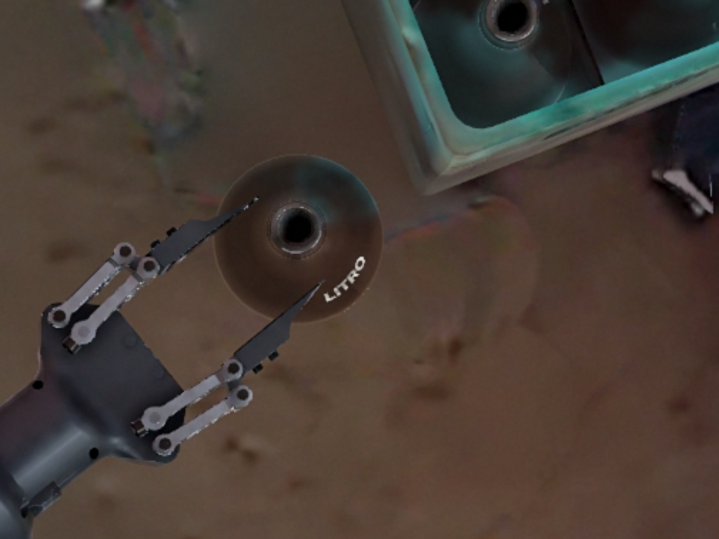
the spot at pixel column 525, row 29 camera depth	93.4 cm.
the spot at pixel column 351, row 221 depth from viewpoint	102.3 cm.
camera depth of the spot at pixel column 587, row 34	107.6 cm.
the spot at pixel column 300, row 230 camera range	97.7 cm.
